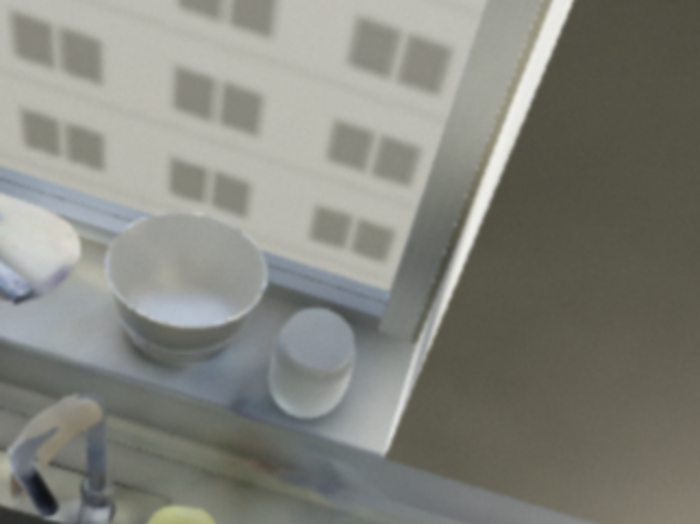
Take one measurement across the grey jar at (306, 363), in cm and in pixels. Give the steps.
Actual size ≈ 10.3 cm
Edges: (271, 363), (353, 363)
Size in the image = 353 - 271 = 82 px
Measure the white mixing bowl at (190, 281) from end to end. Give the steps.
Actual size ≈ 19.9 cm
Edges: (109, 281), (266, 281)
Size in the image = 266 - 109 = 157 px
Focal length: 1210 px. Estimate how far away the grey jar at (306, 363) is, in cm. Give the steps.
Depth = focal length × actual size / size in the image = 1210 × 10.3 / 82 = 152.0 cm
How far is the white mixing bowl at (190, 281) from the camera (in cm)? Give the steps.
Depth = focal length × actual size / size in the image = 1210 × 19.9 / 157 = 153.4 cm
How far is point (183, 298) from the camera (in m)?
1.63
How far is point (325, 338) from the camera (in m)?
1.53
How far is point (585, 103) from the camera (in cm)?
101.7
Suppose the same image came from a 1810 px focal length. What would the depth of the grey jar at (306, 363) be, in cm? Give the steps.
Depth = focal length × actual size / size in the image = 1810 × 10.3 / 82 = 227.4 cm
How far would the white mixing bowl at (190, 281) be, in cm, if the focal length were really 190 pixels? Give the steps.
Depth = focal length × actual size / size in the image = 190 × 19.9 / 157 = 24.1 cm
